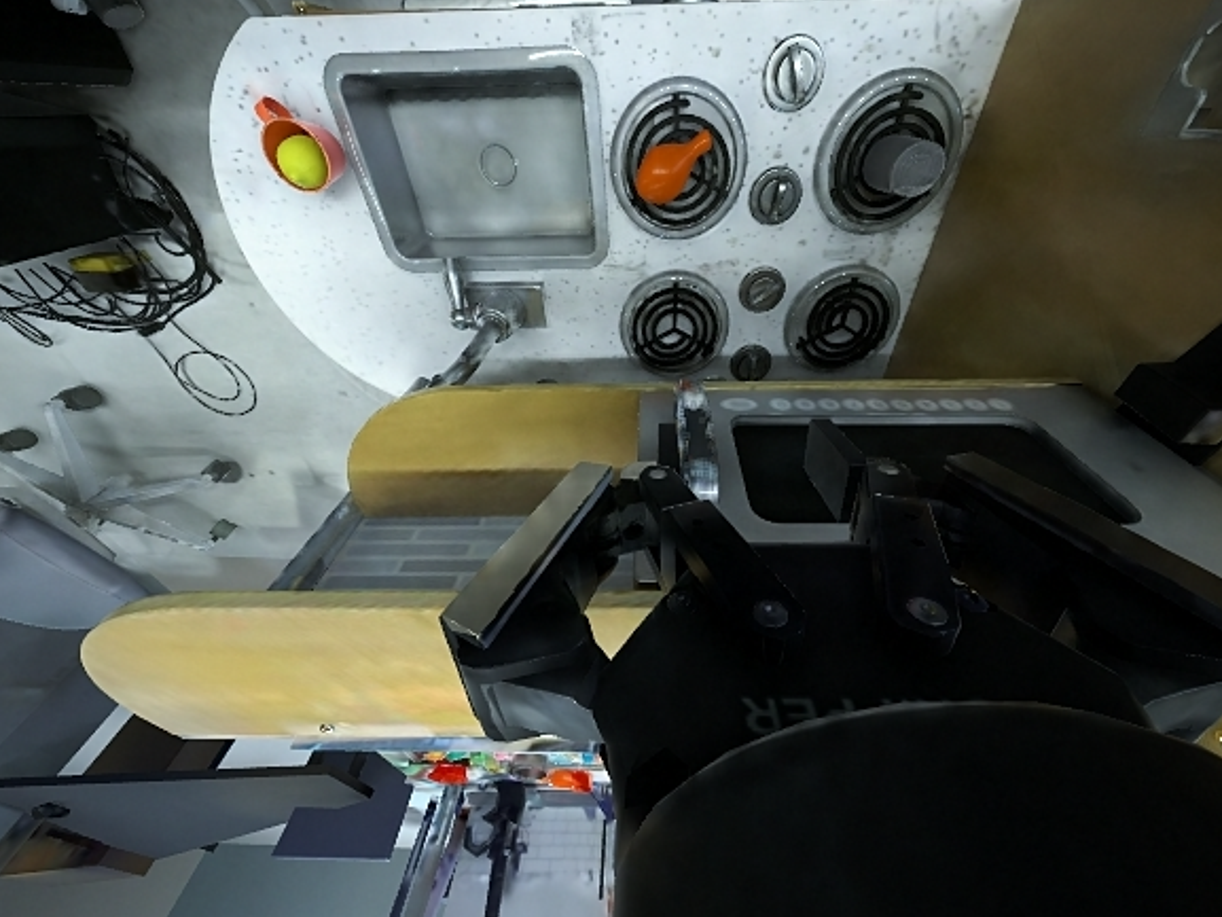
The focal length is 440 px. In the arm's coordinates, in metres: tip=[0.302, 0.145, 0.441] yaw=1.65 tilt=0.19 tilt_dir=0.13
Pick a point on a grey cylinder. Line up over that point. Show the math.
Grey cylinder: at (892, 157)
Going straight down, the gripper lands at: (684, 223)
Error right in the picture ~ 0.173 m
Error up in the picture ~ 0.053 m
Picture right, in the arm's axes = (cos(yaw), sin(yaw)) = (cos(1.65), sin(1.65)) = (-0.079, 0.997)
Picture up, in the arm's axes = (-sin(yaw), cos(yaw)) = (-0.997, -0.079)
Move = error right * picture right + error up * picture up = 0.173 * (-0.079, 0.997) + 0.053 * (-0.997, -0.079) = (-0.067, 0.168) m
New position = tip + move = (0.302, 0.145) + (-0.067, 0.168) = (0.235, 0.313) m
Distance to move = sqrt((-0.067)**2 + 0.168**2) = 0.181 m
Lined up before moving (within 0.02 m)? 0.181 >= 0.02, so no
